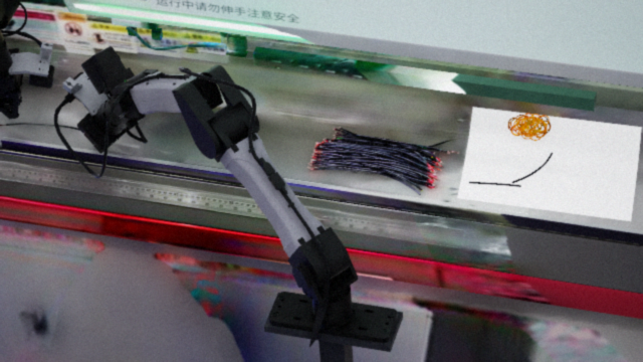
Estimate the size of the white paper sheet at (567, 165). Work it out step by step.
Actual size ≈ 29.7 cm
Edges: (466, 153), (636, 174)
Size in pixels = sqrt((636 - 466)^2 + (174 - 153)^2) = 171 px
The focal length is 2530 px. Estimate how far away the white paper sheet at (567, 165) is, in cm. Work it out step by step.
Distance = focal length * actual size / size in pixels = 2530 * 29.7 / 171 = 439.4 cm
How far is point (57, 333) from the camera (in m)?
4.640
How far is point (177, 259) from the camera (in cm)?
444.1
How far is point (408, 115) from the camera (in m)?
4.435
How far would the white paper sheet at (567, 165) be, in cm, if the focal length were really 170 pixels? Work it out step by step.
Distance = focal length * actual size / size in pixels = 170 * 29.7 / 171 = 29.5 cm
